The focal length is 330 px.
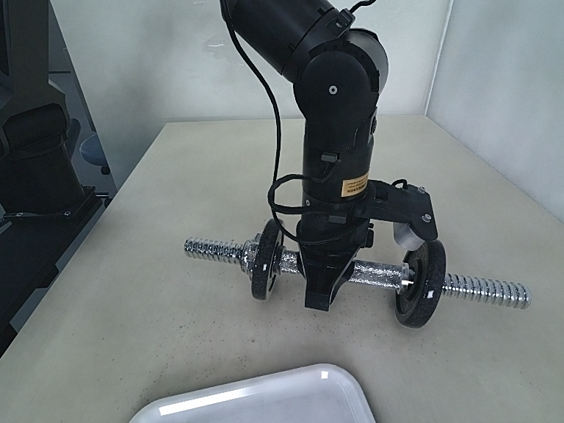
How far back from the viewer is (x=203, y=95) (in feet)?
2.813

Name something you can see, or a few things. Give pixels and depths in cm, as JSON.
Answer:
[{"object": "silver dumbbell bar", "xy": [506, 291], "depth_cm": 30.8}, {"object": "black plate", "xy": [272, 242], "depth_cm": 32.8}]

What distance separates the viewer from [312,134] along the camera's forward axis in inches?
9.60

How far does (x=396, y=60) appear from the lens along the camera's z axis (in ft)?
2.698

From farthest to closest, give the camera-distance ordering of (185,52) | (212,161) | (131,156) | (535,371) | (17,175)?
1. (131,156)
2. (185,52)
3. (212,161)
4. (17,175)
5. (535,371)

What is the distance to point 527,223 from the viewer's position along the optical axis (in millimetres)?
489

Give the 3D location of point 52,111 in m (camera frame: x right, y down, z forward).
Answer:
(-0.293, -0.128, 0.419)

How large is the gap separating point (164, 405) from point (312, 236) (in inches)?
7.44

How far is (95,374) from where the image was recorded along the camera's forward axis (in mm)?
310

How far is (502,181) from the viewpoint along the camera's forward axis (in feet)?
1.953

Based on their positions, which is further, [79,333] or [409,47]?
[409,47]

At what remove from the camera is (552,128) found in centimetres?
50.0

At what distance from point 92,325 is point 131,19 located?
0.709 meters

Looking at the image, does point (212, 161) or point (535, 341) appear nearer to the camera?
point (535, 341)

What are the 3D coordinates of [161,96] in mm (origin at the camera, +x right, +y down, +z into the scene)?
(-315, -300, 857)

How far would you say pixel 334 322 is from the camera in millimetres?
352

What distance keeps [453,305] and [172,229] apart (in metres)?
0.387

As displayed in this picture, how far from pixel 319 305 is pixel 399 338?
124 mm
